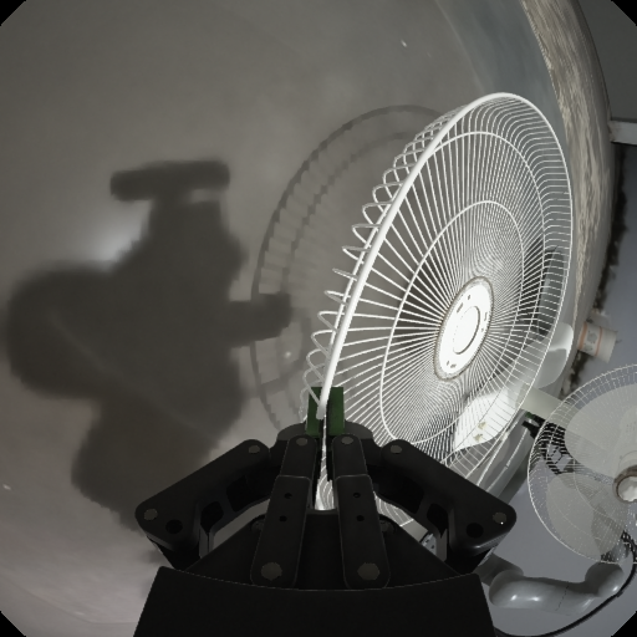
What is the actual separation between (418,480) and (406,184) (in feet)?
0.371

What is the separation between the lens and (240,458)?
10.2 cm

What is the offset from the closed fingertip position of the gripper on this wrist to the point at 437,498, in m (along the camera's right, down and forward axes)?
(0.037, 0.015, -0.073)

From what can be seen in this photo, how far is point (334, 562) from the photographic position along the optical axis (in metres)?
0.064

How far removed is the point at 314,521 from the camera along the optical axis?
78 mm

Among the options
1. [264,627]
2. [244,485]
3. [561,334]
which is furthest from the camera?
[561,334]

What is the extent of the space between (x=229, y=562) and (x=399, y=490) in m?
0.075

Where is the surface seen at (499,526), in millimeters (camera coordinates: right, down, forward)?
(56, 64, 64)

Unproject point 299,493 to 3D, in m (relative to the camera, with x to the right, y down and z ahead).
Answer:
(-0.006, 0.055, 0.083)

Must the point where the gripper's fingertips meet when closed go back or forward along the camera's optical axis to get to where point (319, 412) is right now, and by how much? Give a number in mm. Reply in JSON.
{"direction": "back", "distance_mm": 30}

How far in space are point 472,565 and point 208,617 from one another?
8.1 centimetres

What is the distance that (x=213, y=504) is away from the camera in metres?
0.098

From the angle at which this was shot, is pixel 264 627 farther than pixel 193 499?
No

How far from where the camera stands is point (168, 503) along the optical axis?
0.078 m

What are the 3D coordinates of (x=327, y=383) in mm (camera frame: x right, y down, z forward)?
(4, 27, 122)

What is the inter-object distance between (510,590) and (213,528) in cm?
94.1

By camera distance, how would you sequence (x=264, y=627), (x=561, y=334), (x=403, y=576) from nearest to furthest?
1. (x=264, y=627)
2. (x=403, y=576)
3. (x=561, y=334)

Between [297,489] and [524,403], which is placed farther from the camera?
[524,403]

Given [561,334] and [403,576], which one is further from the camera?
[561,334]

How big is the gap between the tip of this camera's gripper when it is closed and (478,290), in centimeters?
22.1

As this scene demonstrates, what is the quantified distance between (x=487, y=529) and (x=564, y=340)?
858mm

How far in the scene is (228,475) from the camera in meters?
0.094

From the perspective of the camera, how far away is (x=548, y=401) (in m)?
0.480

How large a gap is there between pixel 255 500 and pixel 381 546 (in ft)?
0.204

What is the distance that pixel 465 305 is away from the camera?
0.277 m

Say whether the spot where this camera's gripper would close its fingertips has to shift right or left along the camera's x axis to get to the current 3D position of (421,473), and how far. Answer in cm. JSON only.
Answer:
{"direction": "right", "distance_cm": 3.2}

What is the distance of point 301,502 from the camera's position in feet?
0.262
